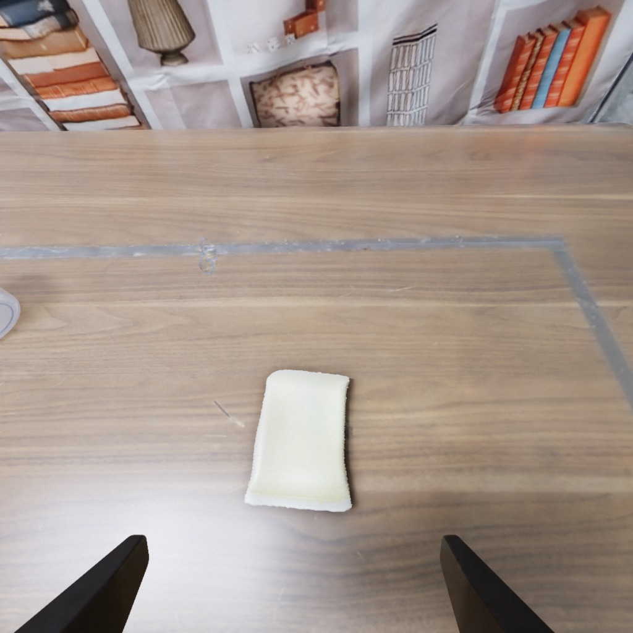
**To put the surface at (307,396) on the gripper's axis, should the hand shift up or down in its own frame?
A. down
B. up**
A.

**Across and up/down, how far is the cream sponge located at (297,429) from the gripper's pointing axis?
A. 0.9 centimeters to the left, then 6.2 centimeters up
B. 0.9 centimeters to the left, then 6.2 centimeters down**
B.

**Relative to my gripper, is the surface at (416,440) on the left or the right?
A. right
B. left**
A.

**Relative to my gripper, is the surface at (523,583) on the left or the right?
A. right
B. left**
A.

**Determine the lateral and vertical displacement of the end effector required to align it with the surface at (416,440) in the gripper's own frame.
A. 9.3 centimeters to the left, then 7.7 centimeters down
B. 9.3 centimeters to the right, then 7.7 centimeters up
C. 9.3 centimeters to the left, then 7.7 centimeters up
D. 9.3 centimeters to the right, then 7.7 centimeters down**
D.

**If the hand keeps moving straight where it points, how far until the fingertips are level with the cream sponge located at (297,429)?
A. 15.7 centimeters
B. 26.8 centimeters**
A.

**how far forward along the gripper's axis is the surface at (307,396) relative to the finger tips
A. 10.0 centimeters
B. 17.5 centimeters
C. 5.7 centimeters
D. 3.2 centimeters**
B.

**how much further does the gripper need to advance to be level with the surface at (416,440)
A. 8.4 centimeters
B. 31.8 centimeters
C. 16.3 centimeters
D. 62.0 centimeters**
C.

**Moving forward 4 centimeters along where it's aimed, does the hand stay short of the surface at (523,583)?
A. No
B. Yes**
B.

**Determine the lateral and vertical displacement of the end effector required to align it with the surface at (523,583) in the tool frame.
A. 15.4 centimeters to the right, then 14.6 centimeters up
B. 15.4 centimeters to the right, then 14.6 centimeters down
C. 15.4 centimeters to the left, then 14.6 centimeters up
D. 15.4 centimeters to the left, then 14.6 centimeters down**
B.

